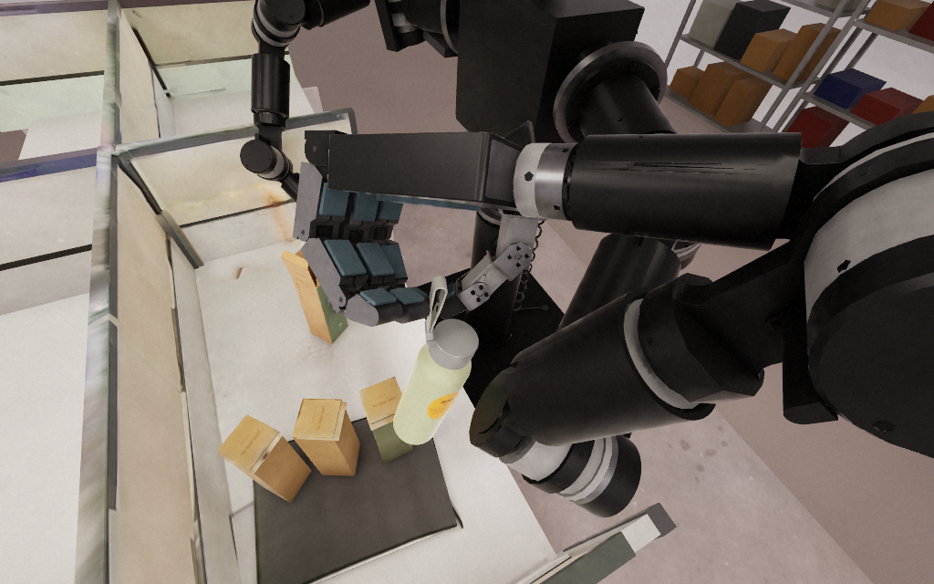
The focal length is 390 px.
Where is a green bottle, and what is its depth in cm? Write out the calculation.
Pixel: (424, 401)
Endpoints: (405, 388), (450, 407)
Span in the image = sqrt((450 - 405)^2 + (407 - 388)^2) = 49 px
Physical span ≈ 5.5 cm
Distance from the camera = focal length * physical span / span in the image = 390 * 5.5 / 49 = 43.8 cm
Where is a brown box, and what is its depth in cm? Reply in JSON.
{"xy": [328, 420], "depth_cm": 61.6}
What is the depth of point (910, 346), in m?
0.095
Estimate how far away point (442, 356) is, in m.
0.367
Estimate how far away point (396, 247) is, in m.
0.345
